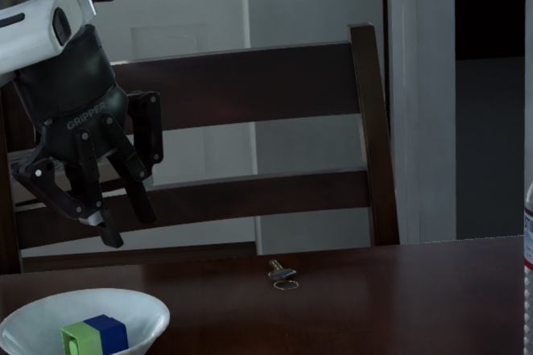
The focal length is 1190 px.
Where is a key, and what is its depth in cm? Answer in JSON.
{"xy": [276, 275], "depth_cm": 109.7}
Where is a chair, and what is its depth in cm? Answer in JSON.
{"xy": [235, 84], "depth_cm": 121.4}
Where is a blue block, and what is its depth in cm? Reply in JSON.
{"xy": [119, 343], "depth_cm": 93.4}
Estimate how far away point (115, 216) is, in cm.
119.9
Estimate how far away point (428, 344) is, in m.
0.95
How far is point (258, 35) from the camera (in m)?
2.71
